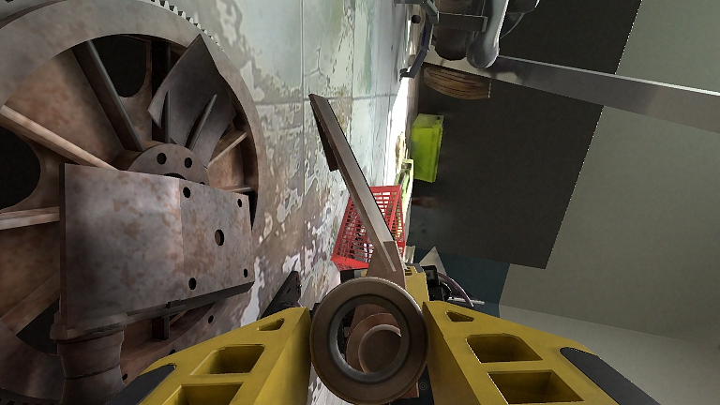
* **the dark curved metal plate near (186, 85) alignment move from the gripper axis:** Left by 15.4 centimetres, up by 2.9 centimetres
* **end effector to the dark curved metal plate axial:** 24.1 centimetres
